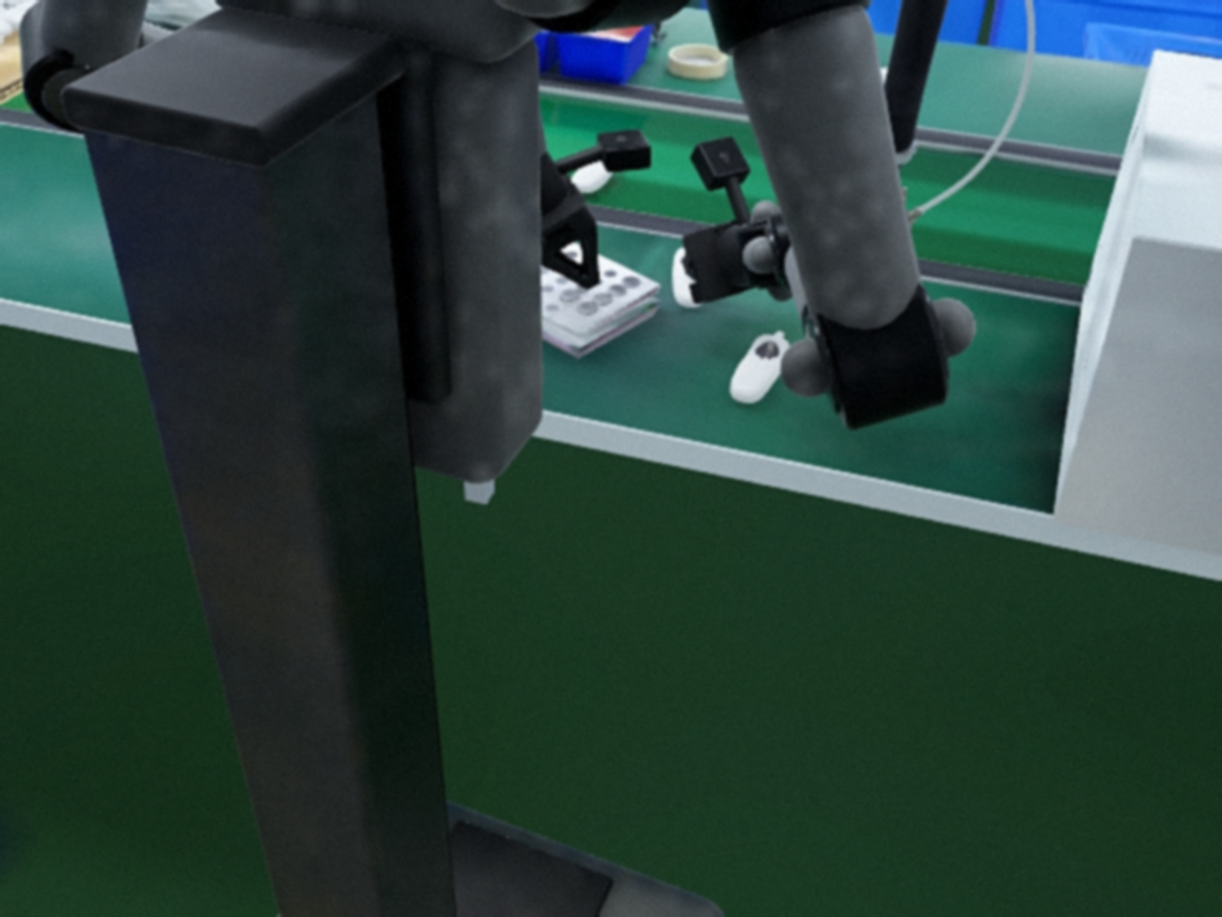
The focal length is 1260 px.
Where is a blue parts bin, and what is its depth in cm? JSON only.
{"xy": [611, 69], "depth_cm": 171.1}
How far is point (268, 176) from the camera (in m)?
0.56
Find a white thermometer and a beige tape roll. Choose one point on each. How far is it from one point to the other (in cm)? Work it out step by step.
White thermometer: pixel (757, 371), depth ~ 115.0 cm
Beige tape roll: pixel (680, 63), depth ~ 174.8 cm
Gap across the image ~ 47.0 cm
Depth gap = 174.8 - 115.0 = 59.8 cm
Distance = sqrt(gap across the image**2 + depth gap**2) = sqrt(47.0**2 + 59.8**2) = 76.1 cm
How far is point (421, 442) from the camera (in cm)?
81.0
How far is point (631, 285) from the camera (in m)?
1.24
